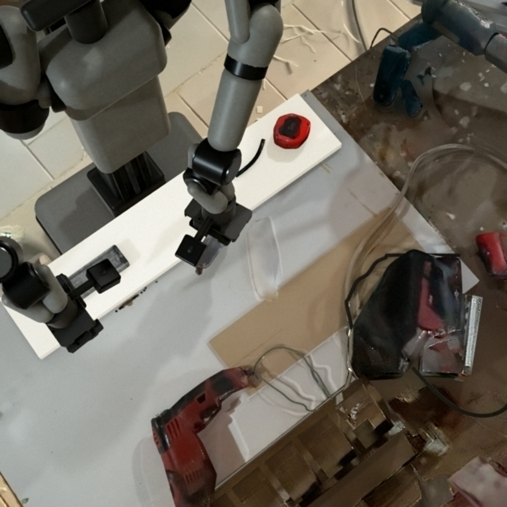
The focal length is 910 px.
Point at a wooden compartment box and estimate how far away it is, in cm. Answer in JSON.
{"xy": [309, 469], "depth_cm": 155.9}
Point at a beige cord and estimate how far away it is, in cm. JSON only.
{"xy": [402, 193], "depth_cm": 171.0}
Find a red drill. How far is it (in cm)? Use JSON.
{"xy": [194, 474], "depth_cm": 151.5}
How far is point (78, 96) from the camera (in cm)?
144.0
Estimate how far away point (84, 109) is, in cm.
148.1
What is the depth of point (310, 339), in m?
1.64
